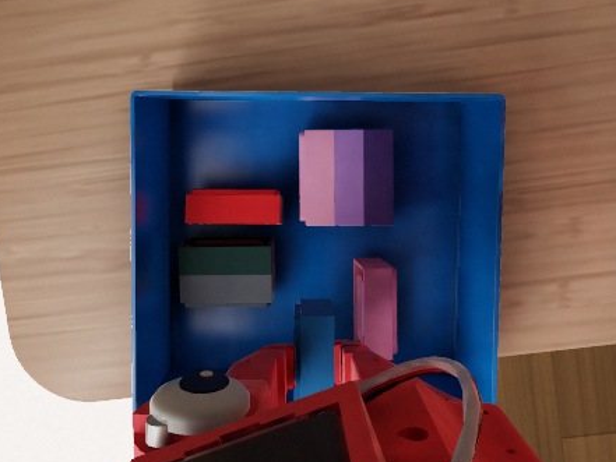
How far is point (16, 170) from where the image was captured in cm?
21.4

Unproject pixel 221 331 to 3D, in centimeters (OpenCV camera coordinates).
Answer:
(-3.2, 3.5, 22.4)

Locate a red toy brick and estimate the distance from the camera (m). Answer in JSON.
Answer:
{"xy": [231, 200], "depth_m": 0.199}

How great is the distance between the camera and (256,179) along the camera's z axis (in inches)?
8.39

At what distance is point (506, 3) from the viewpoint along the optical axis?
20.2cm

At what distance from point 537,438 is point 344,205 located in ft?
3.188

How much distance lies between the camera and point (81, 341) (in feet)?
0.746

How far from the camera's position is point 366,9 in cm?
20.3

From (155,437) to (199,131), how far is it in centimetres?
13.4

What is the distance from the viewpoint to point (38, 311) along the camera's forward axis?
0.738 ft

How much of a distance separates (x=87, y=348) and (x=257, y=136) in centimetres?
10.2

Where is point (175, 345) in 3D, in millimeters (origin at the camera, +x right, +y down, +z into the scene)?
(-49, 40, 226)

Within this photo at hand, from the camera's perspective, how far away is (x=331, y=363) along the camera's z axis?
0.178m

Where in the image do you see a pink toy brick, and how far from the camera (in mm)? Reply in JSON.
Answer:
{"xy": [370, 300], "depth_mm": 204}

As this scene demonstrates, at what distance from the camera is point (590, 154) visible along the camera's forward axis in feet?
0.699

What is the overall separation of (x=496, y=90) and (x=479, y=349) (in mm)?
88
